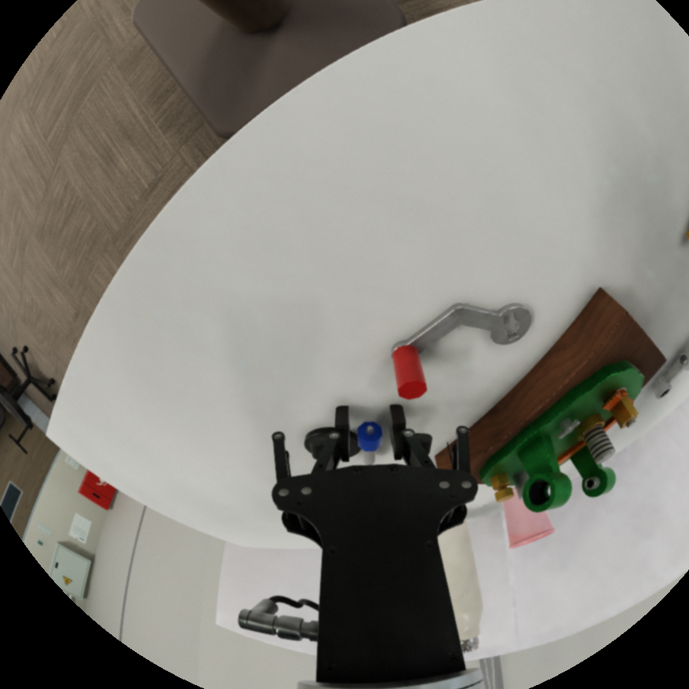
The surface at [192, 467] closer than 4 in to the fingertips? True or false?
false
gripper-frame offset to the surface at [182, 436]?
left 6.4 in, down 2.1 in and forward 0.8 in
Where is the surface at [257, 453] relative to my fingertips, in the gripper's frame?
left 3.6 in, down 2.5 in and forward 0.9 in
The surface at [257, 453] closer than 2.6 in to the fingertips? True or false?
false
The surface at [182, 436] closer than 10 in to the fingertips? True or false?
true
